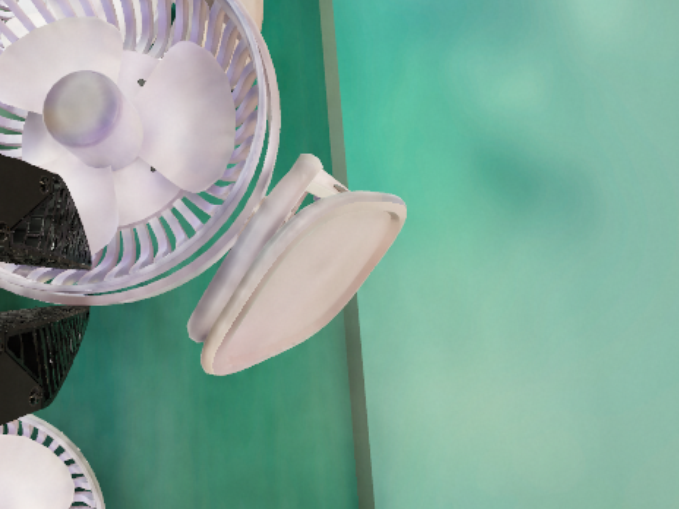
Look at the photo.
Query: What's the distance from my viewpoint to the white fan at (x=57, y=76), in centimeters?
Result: 20.4 cm
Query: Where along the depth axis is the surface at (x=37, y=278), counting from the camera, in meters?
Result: 0.174 m
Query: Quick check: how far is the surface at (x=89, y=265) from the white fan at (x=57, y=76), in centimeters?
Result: 9.6 cm
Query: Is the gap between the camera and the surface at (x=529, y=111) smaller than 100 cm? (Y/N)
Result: Y
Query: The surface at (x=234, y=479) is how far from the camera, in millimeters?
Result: 331 mm
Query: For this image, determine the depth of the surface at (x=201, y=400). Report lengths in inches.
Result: 13.1 in
